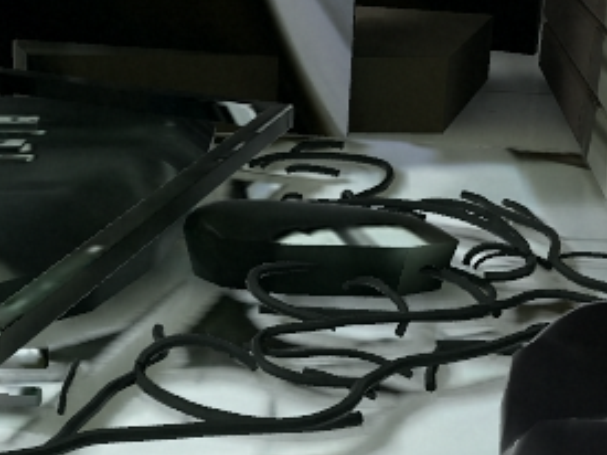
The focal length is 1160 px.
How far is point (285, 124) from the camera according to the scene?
0.927 meters

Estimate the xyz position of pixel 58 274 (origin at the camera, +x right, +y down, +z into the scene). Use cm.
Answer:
(-13.2, 2.5, 62.0)

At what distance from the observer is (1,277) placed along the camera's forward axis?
0.650 m

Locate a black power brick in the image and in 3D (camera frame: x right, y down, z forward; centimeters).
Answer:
[268, 226], at (-2.3, -0.1, 73.0)

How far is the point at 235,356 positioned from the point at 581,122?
0.526 meters

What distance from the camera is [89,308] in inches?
27.51

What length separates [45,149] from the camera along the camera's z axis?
0.825 m

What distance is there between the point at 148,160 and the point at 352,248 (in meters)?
0.178

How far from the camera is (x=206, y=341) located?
2.074 feet

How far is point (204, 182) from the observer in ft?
2.552

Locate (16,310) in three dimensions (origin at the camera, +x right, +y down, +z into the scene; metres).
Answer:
(-0.144, 0.042, 0.580)

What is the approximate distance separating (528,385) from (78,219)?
1.020 feet

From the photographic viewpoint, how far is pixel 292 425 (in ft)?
1.819

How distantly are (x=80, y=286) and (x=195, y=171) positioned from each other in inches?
6.91

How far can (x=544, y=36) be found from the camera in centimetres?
132.1
